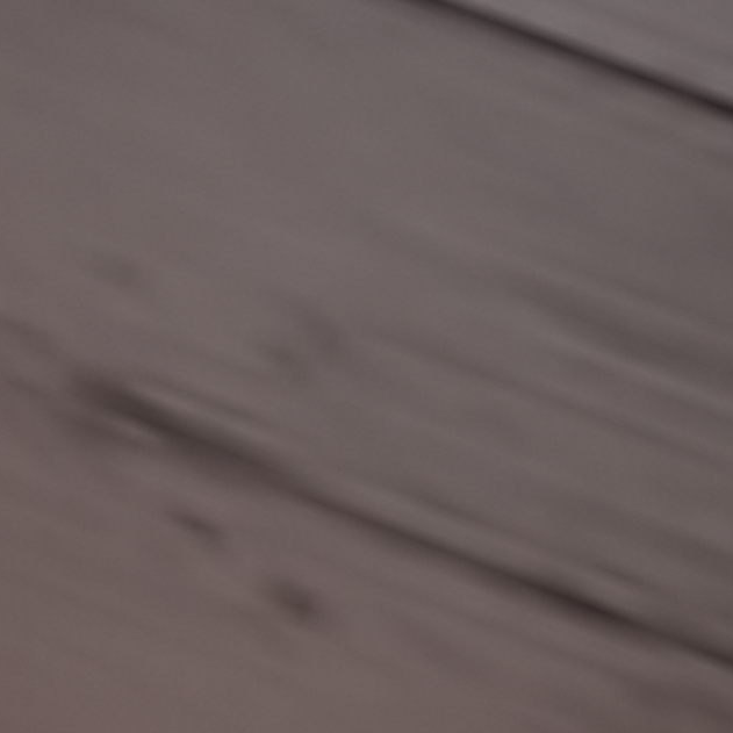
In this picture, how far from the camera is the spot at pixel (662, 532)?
405 millimeters

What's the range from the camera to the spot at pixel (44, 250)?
408 millimeters

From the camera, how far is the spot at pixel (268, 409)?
411 millimeters

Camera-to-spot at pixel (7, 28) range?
395 millimeters

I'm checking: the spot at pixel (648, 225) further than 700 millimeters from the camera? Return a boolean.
false

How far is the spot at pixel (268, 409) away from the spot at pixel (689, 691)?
43 millimeters

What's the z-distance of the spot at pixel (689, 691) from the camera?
415 millimeters

